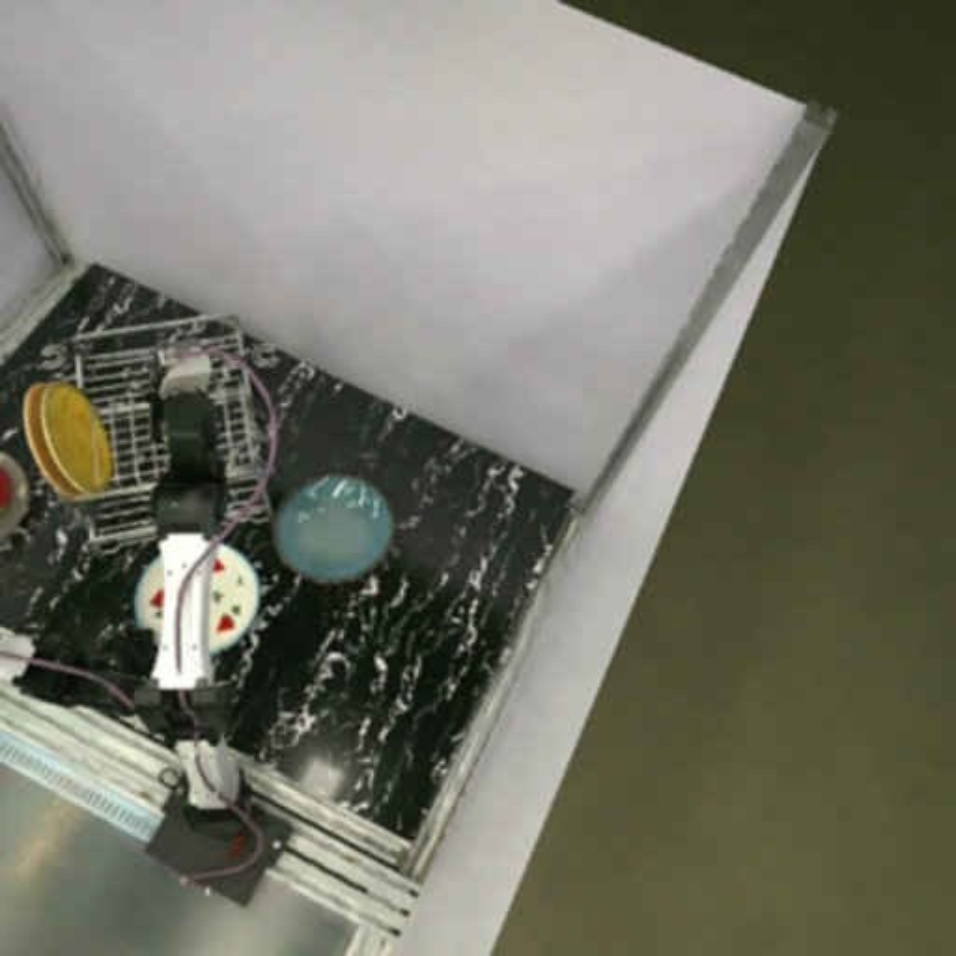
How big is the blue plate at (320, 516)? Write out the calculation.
Actual size ≈ 21.5 cm
Edges: (272, 529), (393, 529)
Apparent size = 393 − 272 = 121 px
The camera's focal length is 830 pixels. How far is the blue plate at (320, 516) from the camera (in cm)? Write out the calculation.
Depth = focal length × actual size ÷ apparent size = 830 × 21.5 ÷ 121 = 147.5 cm
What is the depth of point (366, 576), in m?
1.51
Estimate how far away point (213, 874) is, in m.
1.26
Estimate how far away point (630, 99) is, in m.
0.88
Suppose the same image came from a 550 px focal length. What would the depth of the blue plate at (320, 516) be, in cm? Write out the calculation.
Depth = focal length × actual size ÷ apparent size = 550 × 21.5 ÷ 121 = 97.7 cm
